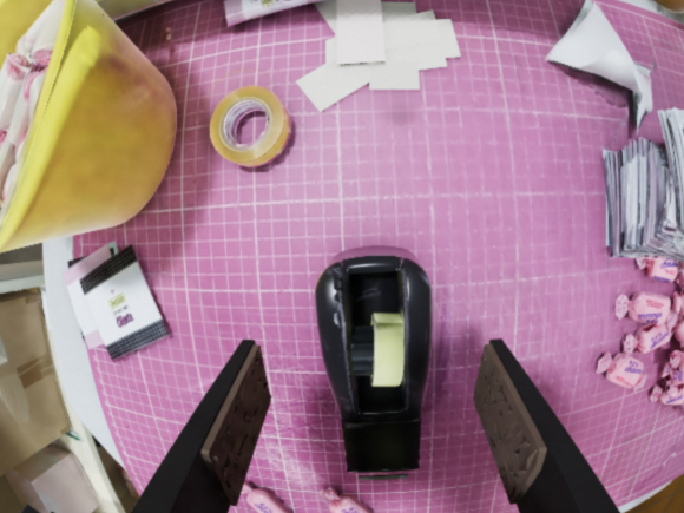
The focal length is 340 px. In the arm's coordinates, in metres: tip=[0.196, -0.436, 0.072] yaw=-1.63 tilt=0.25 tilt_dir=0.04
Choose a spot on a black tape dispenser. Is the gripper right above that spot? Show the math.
Black tape dispenser: at (376, 407)
Spot straight below the gripper: (373, 336)
Offset right in the picture ≈ 0.002 m
Offset up in the picture ≈ -0.029 m
Picture right, in the arm's axes = (cos(yaw), sin(yaw)) = (cos(-1.63), sin(-1.63)) = (-0.059, -0.998)
Picture up, in the arm's axes = (-sin(yaw), cos(yaw)) = (0.998, -0.059)
Move = offset right × picture right + offset up × picture up = 0.002 × (-0.059, -0.998) + (-0.029) × (0.998, -0.059) = (-0.029, 0.000) m
Target = tip + move = (0.196, -0.436) + (-0.029, 0.000) = (0.167, -0.436) m
Distance to move = √((-0.029)² + 0.000²) = 0.029 m
Lined up (within 0.02 m)? 0.029 ≥ 0.02, so no
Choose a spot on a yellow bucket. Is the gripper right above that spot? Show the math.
Yellow bucket: at (85, 176)
Spot straight below the gripper: (373, 336)
Offset right in the picture ≈ -0.128 m
Offset up in the picture ≈ 0.071 m
Picture right, in the arm's axes = (cos(yaw), sin(yaw)) = (cos(-1.63), sin(-1.63)) = (-0.059, -0.998)
Picture up, in the arm's axes = (-sin(yaw), cos(yaw)) = (0.998, -0.059)
Move = offset right × picture right + offset up × picture up = -0.128 × (-0.059, -0.998) + 0.071 × (0.998, -0.059) = (0.078, 0.124) m
Target = tip + move = (0.196, -0.436) + (0.078, 0.124) = (0.274, -0.312) m
Distance to move = √(0.078² + 0.124²) = 0.146 m
Lined up (within 0.02 m)? 0.146 ≥ 0.02, so no
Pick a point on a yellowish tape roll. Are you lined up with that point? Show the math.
Yellowish tape roll: at (223, 127)
Spot straight below the gripper: (373, 336)
Offset right in the picture ≈ -0.083 m
Offset up in the picture ≈ 0.103 m
Picture right, in the arm's axes = (cos(yaw), sin(yaw)) = (cos(-1.63), sin(-1.63)) = (-0.059, -0.998)
Picture up, in the arm's axes = (-sin(yaw), cos(yaw)) = (0.998, -0.059)
Move = offset right × picture right + offset up × picture up = -0.083 × (-0.059, -0.998) + 0.103 × (0.998, -0.059) = (0.108, 0.077) m
Target = tip + move = (0.196, -0.436) + (0.108, 0.077) = (0.304, -0.359) m
Distance to move = √(0.108² + 0.077²) = 0.133 m
Lined up (within 0.02 m)? 0.133 ≥ 0.02, so no
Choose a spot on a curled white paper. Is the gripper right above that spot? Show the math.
Curled white paper: at (600, 39)
Spot straight below the gripper: (373, 336)
Offset right in the picture ≈ 0.152 m
Offset up in the picture ≈ 0.175 m
Picture right, in the arm's axes = (cos(yaw), sin(yaw)) = (cos(-1.63), sin(-1.63)) = (-0.059, -0.998)
Picture up, in the arm's axes = (-sin(yaw), cos(yaw)) = (0.998, -0.059)
Move = offset right × picture right + offset up × picture up = 0.152 × (-0.059, -0.998) + 0.175 × (0.998, -0.059) = (0.166, -0.162) m
Target = tip + move = (0.196, -0.436) + (0.166, -0.162) = (0.362, -0.598) m
Distance to move = √(0.166² + (-0.162)²) = 0.232 m
Lined up (within 0.02 m)? 0.232 ≥ 0.02, so no
